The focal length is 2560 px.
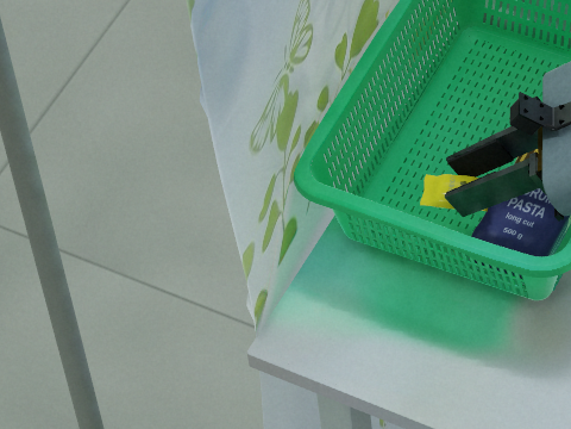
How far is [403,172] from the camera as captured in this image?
2358 mm

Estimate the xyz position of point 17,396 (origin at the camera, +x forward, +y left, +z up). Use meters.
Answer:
(3.148, 0.329, -0.223)

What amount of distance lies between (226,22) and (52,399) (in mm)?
1229

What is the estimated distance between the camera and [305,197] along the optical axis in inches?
87.82

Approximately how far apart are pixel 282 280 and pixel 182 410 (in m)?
0.858

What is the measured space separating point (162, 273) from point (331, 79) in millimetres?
1021

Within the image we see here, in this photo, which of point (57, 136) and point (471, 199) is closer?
point (471, 199)

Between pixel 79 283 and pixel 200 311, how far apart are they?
0.540 feet

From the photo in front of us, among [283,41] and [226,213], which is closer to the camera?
[283,41]

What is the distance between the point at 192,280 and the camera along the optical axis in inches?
127.33

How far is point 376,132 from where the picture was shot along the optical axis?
2343mm

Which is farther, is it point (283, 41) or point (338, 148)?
point (338, 148)

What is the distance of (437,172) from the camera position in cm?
235.5

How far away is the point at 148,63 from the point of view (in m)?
3.465

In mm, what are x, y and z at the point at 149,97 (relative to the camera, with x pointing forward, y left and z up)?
(3428, 182, 157)

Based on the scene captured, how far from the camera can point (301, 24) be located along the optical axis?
2143 mm

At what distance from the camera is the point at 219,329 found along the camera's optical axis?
10.447 ft
